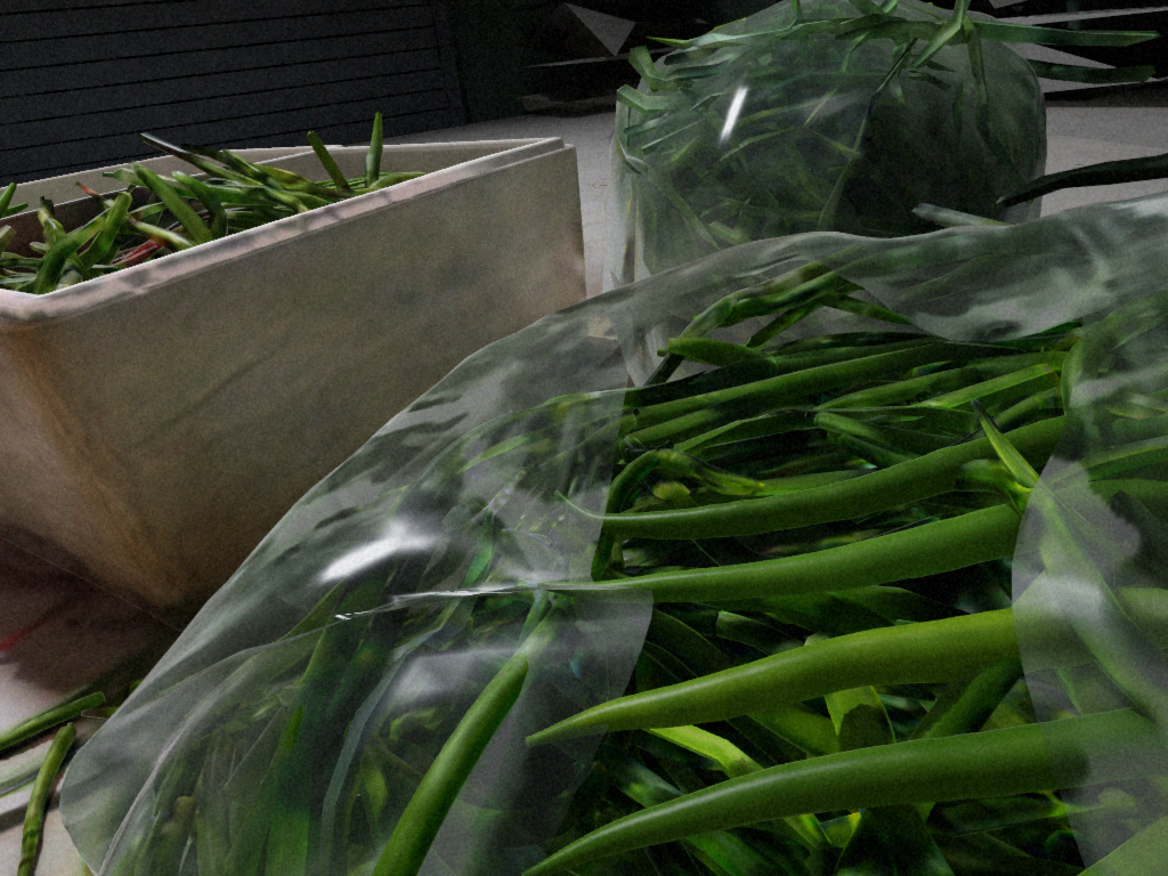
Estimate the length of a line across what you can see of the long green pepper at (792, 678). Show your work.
True size ≈ 1.2 cm
Endpoints: (788, 650), (797, 702)
Apparent size = √((797 − 788)² + (702 − 650)²) = 53 px
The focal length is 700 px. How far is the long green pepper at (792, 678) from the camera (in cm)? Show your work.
Depth = focal length × true size ÷ apparent size = 700 × 1.2 ÷ 53 = 15.8 cm
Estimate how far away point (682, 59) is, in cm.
51.1
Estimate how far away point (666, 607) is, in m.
0.220
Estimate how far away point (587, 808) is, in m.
0.171
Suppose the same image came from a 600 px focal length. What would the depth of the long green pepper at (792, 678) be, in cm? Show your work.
Depth = focal length × true size ÷ apparent size = 600 × 1.2 ÷ 53 = 13.6 cm
